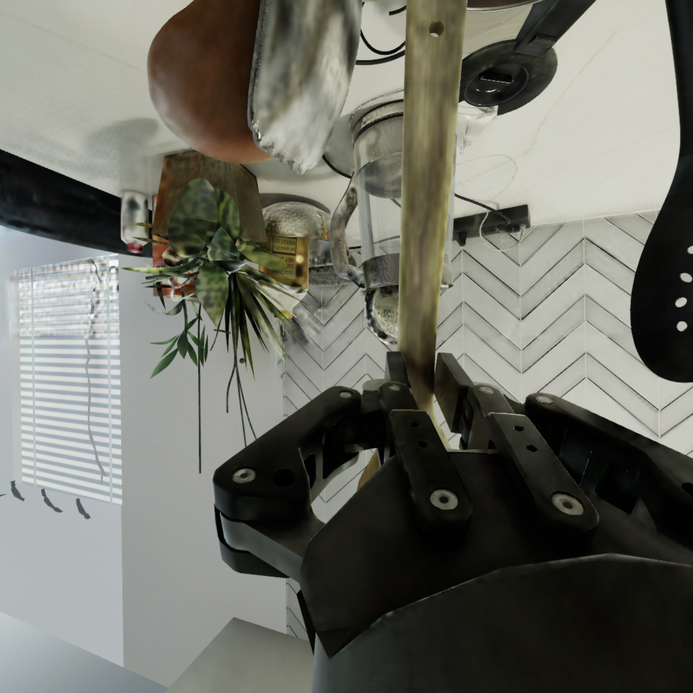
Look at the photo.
How far apart sideways are the gripper tips and the metal utensil seen at x=304, y=55, and in what direction in inches? A rough figure will do. Reply in plain English. Answer: Roughly 2 inches to the left.
you need to point at the metal utensil seen at x=304, y=55 - up or down in your camera picture? Reply in plain English. Answer: Nudge it up.
